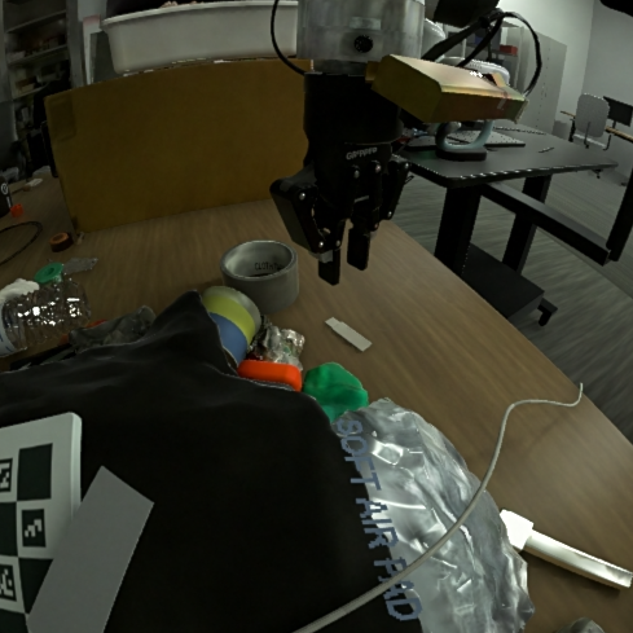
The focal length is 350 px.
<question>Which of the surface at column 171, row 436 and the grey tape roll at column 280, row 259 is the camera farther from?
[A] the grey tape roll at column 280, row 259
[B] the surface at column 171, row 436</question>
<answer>A</answer>
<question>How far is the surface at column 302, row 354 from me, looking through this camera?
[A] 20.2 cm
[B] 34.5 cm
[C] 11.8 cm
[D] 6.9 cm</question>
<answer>B</answer>
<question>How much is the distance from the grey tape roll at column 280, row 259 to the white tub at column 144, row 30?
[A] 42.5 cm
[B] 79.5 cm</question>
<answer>A</answer>
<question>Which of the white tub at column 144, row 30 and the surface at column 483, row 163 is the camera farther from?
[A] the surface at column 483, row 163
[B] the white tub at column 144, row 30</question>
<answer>A</answer>
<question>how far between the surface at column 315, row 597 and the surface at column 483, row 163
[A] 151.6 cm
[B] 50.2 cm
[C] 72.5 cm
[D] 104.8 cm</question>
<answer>C</answer>
